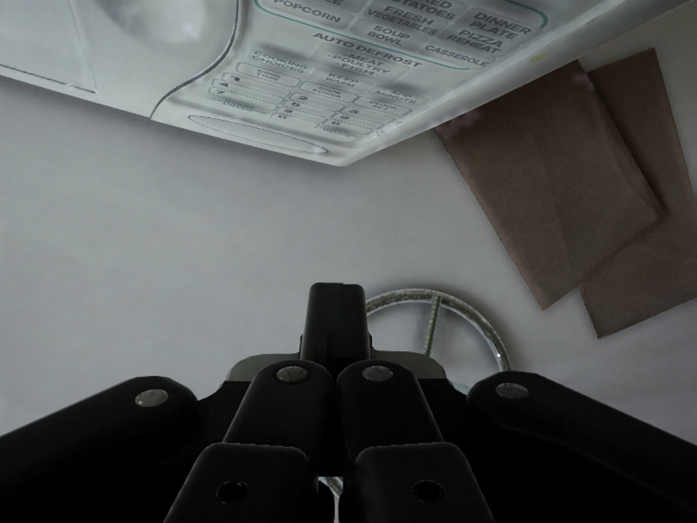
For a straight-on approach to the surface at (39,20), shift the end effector 0.100 m to the left and 0.063 m up.
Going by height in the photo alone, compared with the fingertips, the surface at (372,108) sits higher.
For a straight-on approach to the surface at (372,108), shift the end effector 0.010 m to the right and 0.034 m up.
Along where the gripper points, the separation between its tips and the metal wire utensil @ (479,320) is 0.211 m.
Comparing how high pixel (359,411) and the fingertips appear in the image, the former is lower.
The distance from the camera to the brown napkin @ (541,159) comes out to 0.388 m.
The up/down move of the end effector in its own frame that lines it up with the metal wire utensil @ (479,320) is 0.098 m down.
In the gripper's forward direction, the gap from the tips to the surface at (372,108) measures 0.104 m.
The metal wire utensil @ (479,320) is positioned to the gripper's right.
